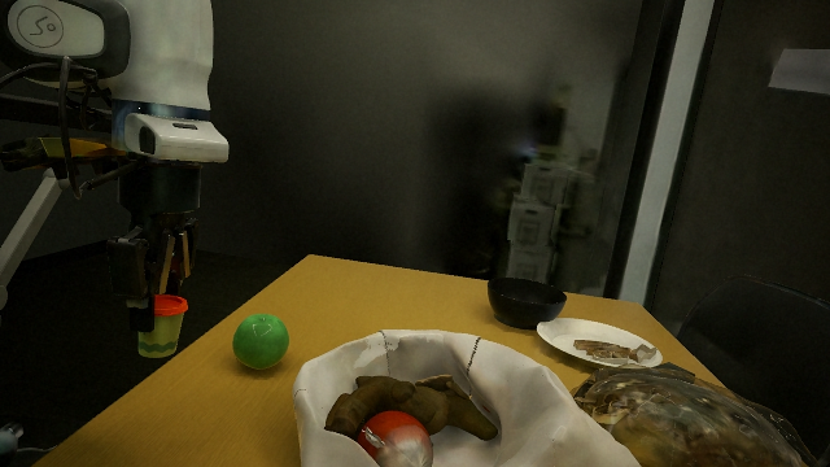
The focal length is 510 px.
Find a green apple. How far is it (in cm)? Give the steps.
Position in the image: (271, 335)
Opposite edges: (249, 365), (274, 315)
Size in pixels = √((274 - 249)² + (365 - 315)²) = 56 px
True size ≈ 8.1 cm
Distance from the camera = focal length · true size / size in pixels = 510 · 8.1 / 56 = 73.8 cm
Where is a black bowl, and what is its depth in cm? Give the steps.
Position in the image: (521, 309)
Opposite edges: (489, 298), (561, 310)
Size in pixels = √((561 - 489)² + (310 - 298)²) = 73 px
True size ≈ 14.9 cm
Distance from the camera = focal length · true size / size in pixels = 510 · 14.9 / 73 = 104.1 cm
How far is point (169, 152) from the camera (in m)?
0.442
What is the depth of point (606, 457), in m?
0.459
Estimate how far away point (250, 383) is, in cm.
72.9
